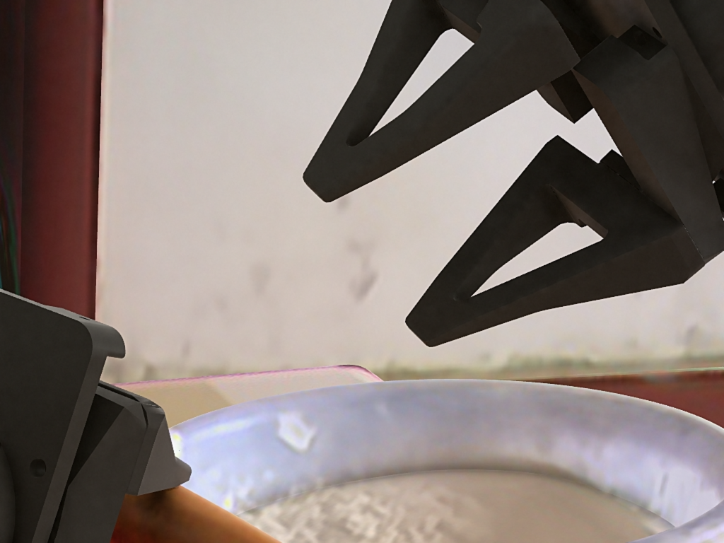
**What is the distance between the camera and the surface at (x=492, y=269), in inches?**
27.6 inches

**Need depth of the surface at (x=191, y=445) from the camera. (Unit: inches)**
37.2 inches

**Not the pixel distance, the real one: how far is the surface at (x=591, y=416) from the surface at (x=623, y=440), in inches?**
0.7 inches

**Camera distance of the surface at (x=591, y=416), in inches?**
38.5 inches

